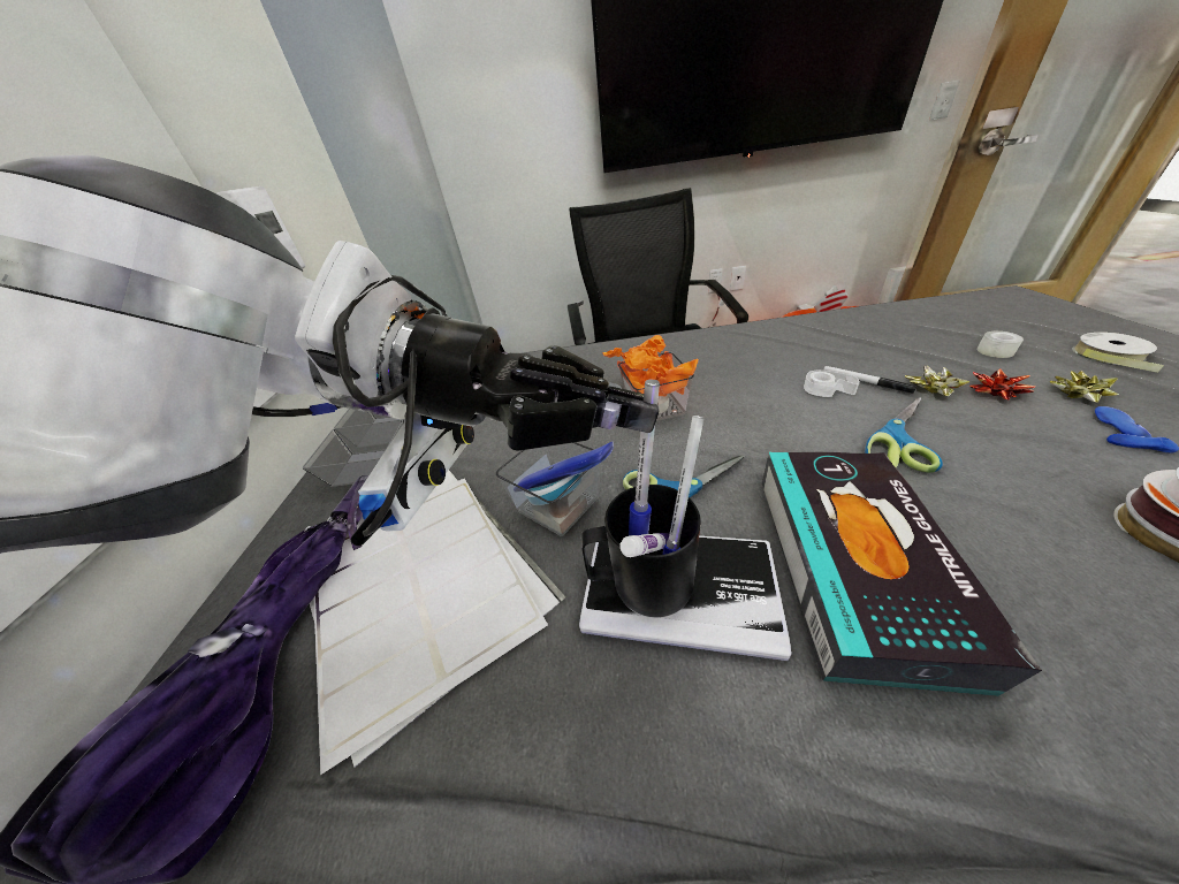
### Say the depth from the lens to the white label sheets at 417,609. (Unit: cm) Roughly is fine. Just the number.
42

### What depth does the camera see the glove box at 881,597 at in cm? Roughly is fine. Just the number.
32

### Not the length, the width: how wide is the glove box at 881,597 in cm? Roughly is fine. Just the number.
16

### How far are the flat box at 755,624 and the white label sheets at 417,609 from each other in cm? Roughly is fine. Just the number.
35

